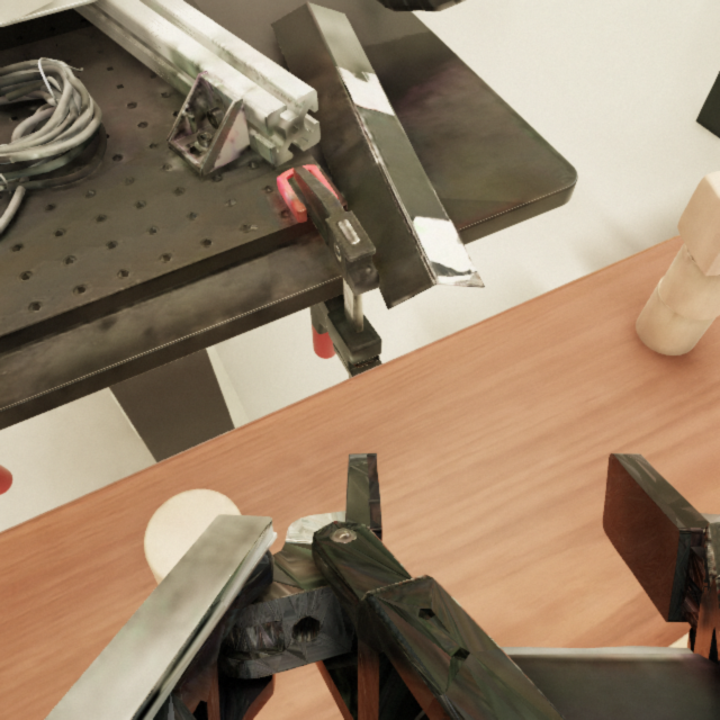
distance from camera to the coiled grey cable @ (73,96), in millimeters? about 428 millimeters
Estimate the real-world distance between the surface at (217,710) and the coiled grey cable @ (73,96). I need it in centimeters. about 43 centimeters
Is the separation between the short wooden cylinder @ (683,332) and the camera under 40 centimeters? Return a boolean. true
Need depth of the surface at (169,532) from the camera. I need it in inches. about 8 inches
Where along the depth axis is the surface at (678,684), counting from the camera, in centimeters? about 9 centimeters
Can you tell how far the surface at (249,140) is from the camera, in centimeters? about 43 centimeters
